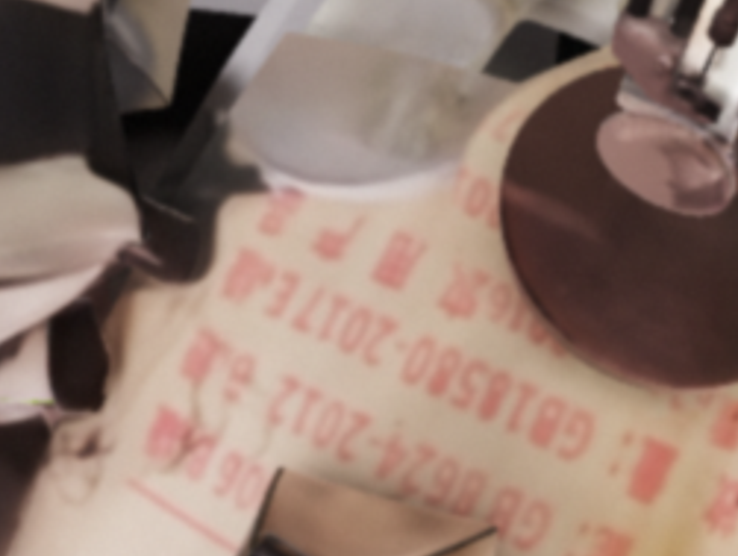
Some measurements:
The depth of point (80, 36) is 34.9 cm.
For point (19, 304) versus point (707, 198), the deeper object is point (19, 304).
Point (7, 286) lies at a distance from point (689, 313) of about 35.1 cm.
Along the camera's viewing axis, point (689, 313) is 26.8 cm out.
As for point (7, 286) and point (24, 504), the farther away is point (24, 504).
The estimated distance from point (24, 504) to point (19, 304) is 13.4 cm.
